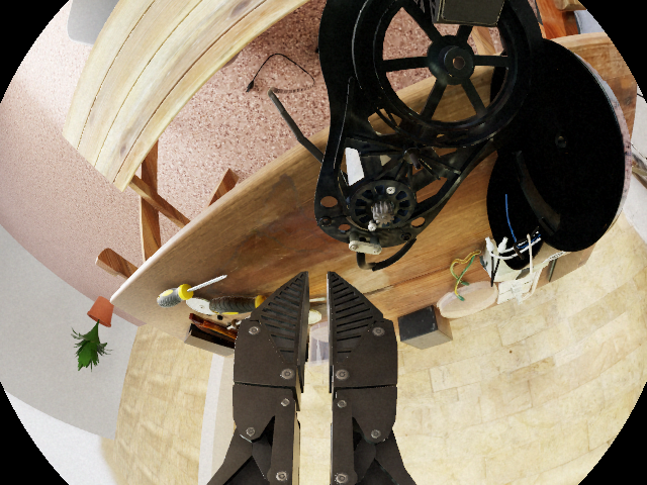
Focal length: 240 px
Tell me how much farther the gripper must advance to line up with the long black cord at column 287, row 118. ~9.5 cm
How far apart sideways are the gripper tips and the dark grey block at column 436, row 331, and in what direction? right 19.5 cm
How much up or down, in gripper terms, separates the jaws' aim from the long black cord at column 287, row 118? up 10.2 cm
